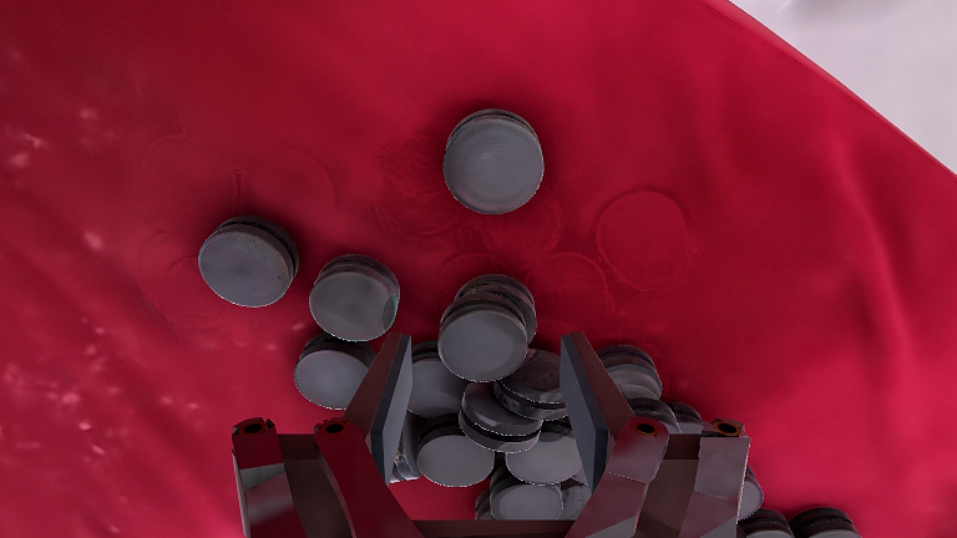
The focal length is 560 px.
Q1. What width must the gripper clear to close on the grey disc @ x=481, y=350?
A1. ~32 mm

